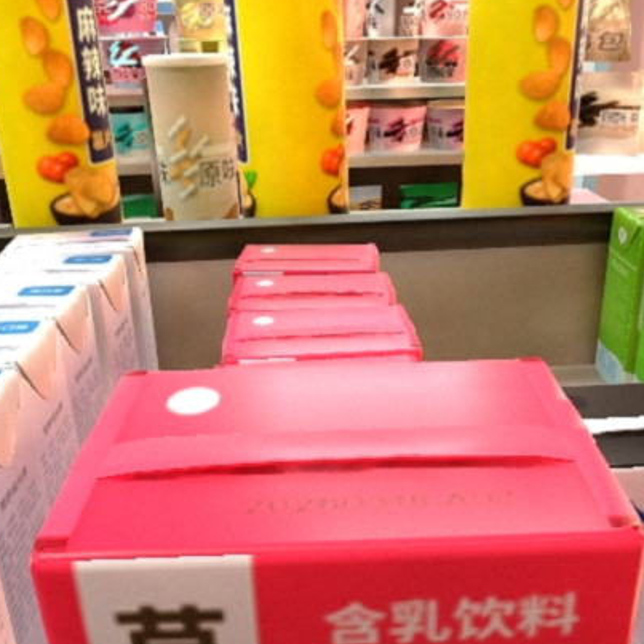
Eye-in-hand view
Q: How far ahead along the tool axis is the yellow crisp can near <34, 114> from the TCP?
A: 327 mm.
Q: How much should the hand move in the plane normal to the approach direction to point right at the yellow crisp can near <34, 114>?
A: 180 mm left and 38 mm up.
